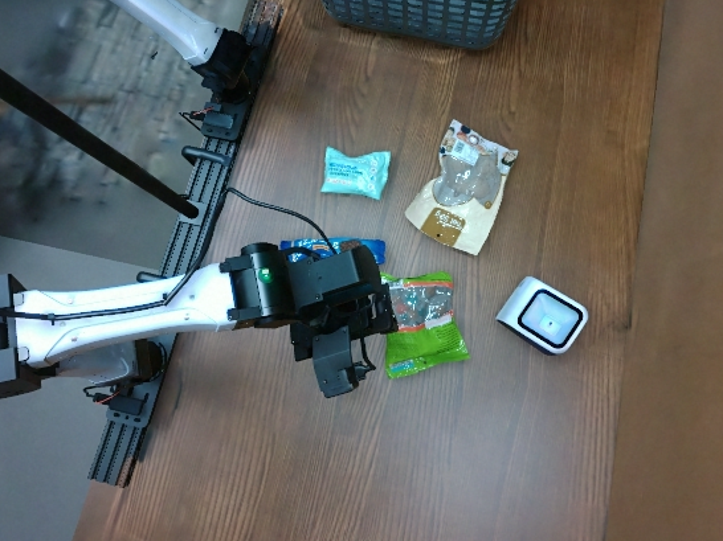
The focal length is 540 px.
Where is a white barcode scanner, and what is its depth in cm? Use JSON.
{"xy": [540, 312], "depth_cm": 88.1}
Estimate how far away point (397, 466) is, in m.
0.864
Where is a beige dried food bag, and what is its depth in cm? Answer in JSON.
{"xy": [469, 208], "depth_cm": 93.6}
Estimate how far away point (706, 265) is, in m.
0.691
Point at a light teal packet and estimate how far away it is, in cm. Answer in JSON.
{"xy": [339, 172], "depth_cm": 96.1}
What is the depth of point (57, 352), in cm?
46.5
